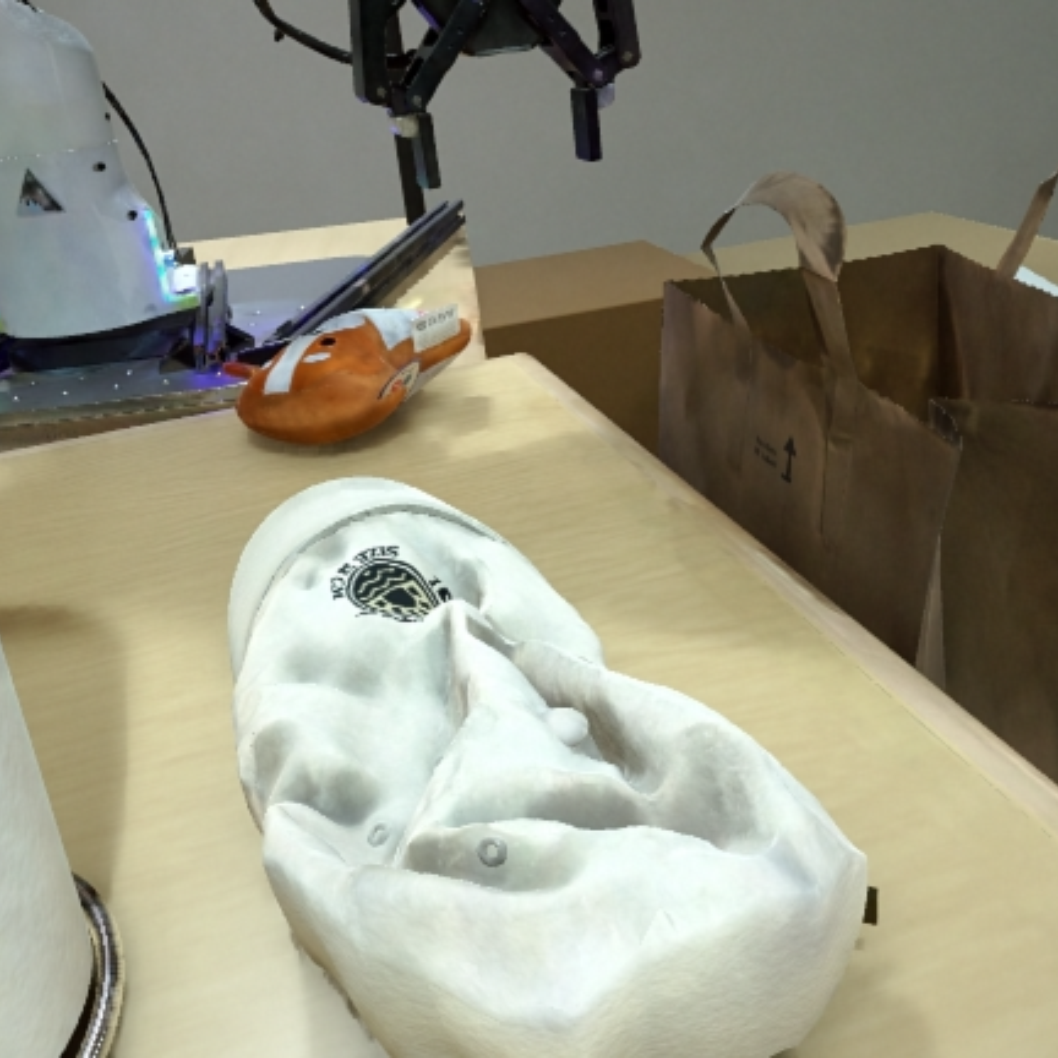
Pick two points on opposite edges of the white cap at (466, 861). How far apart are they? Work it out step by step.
Physical size: about 9.9 cm
Opposite edges: (353, 1004), (618, 673)
Apparent size = sqrt((618 - 353)^2 + (1004 - 673)^2) = 424 px
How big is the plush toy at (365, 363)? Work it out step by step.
Physical size: about 13.7 cm
Opposite edges: (257, 430), (457, 307)
Apparent size = sqrt((457 - 257)^2 + (430 - 307)^2) = 235 px
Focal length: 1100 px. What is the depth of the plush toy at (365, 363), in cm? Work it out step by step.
Depth = focal length * physical size / apparent size = 1100 * 13.7 / 235 = 64.1 cm
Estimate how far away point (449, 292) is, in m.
1.125
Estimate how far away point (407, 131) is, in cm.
56.4
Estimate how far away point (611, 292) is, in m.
2.055
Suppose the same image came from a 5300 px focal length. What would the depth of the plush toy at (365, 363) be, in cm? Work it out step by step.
Depth = focal length * physical size / apparent size = 5300 * 13.7 / 235 = 309.0 cm
